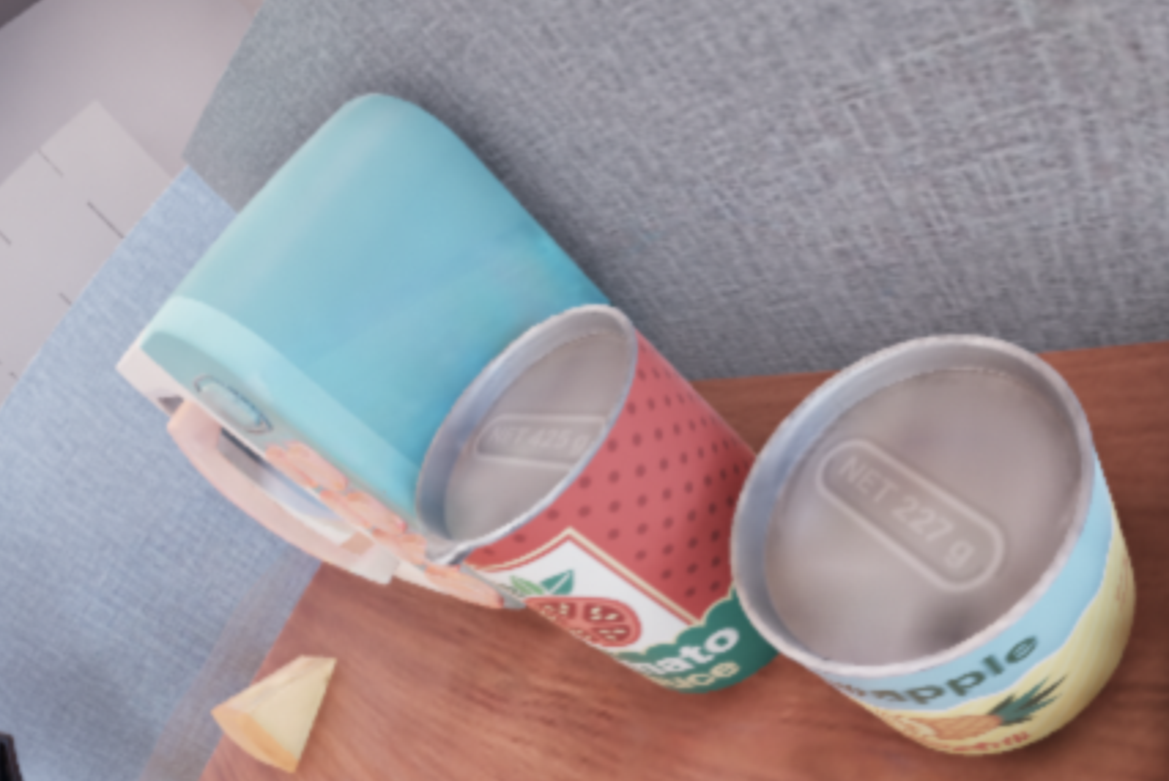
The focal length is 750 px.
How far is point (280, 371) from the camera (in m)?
0.167
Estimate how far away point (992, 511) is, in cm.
11.1
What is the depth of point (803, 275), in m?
0.215
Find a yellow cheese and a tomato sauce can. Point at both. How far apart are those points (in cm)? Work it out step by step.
Yellow cheese: pixel (288, 691), depth ≈ 26.6 cm
Tomato sauce can: pixel (631, 546), depth ≈ 14.2 cm
Offset across the image ≈ 19.1 cm
Depth offset = 26.6 - 14.2 = 12.4 cm
Straight-line distance = √(offset across the image² + depth offset²) = √(19.1² + 12.4²) = 22.8 cm
